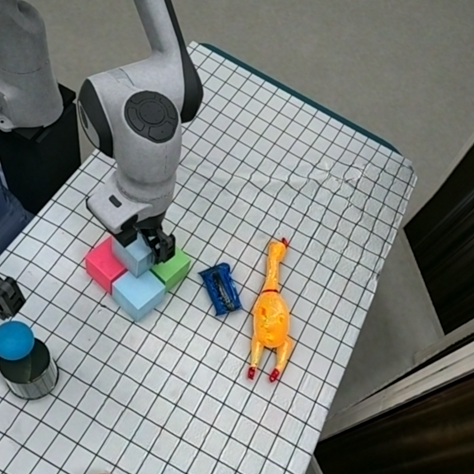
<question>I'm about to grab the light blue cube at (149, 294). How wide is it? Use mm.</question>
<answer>94 millimetres</answer>
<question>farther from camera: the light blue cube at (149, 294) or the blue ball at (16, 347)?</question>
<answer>the light blue cube</answer>
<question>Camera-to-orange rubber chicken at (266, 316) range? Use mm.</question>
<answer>1014 millimetres</answer>
